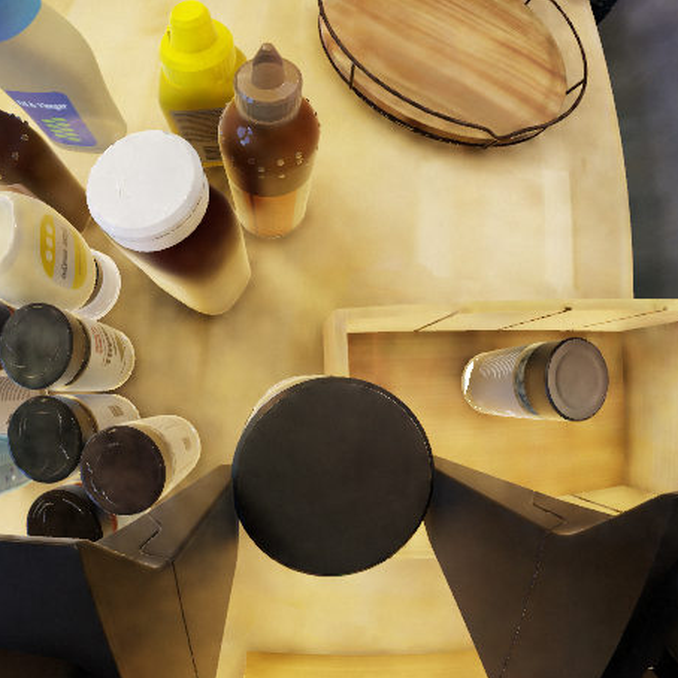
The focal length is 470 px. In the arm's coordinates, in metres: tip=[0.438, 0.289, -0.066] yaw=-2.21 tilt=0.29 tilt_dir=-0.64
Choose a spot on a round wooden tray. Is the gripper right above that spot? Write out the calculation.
Round wooden tray: pixel (492, 64)
Spot straight below the gripper: (317, 479)
Gap right in the picture ~ 0.178 m
Gap up in the picture ~ 0.290 m
Picture right, in the arm's axes = (cos(yaw), sin(yaw)) = (cos(-2.21), sin(-2.21)) = (-0.597, -0.803)
Picture up, in the arm's axes = (-sin(yaw), cos(yaw)) = (0.803, -0.597)
Move = gap right * picture right + gap up * picture up = 0.178 * (-0.597, -0.803) + 0.290 * (0.803, -0.597) = (0.127, -0.316) m
Goal = tip + move = (0.438, 0.289) + (0.127, -0.316) = (0.565, -0.027) m
Distance to move = sqrt(0.127**2 + (-0.316)**2) = 0.341 m
Lined up (within 0.02 m)? 0.341 >= 0.02, so no
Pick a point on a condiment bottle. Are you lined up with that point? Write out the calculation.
Condiment bottle: pixel (51, 76)
Spot straight below the gripper: (317, 479)
Gap right in the picture ~ -0.138 m
Gap up in the picture ~ 0.213 m
Picture right, in the arm's axes = (cos(yaw), sin(yaw)) = (cos(-2.21), sin(-2.21)) = (-0.597, -0.803)
Picture up, in the arm's axes = (-sin(yaw), cos(yaw)) = (0.803, -0.597)
Move = gap right * picture right + gap up * picture up = -0.138 * (-0.597, -0.803) + 0.213 * (0.803, -0.597) = (0.253, -0.016) m
Goal = tip + move = (0.438, 0.289) + (0.253, -0.016) = (0.691, 0.273) m
Distance to move = sqrt(0.253**2 + (-0.016)**2) = 0.254 m
Lined up (within 0.02 m)? 0.254 >= 0.02, so no
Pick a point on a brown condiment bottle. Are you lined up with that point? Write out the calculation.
Brown condiment bottle: pixel (263, 202)
Spot straight below the gripper: (317, 479)
Gap right in the picture ~ -0.014 m
Gap up in the picture ~ 0.131 m
Picture right, in the arm's axes = (cos(yaw), sin(yaw)) = (cos(-2.21), sin(-2.21)) = (-0.597, -0.803)
Picture up, in the arm's axes = (-sin(yaw), cos(yaw)) = (0.803, -0.597)
Move = gap right * picture right + gap up * picture up = -0.014 * (-0.597, -0.803) + 0.131 * (0.803, -0.597) = (0.114, -0.067) m
Goal = tip + move = (0.438, 0.289) + (0.114, -0.067) = (0.552, 0.222) m
Distance to move = sqrt(0.114**2 + (-0.067)**2) = 0.132 m
Lined up (within 0.02 m)? 0.132 >= 0.02, so no
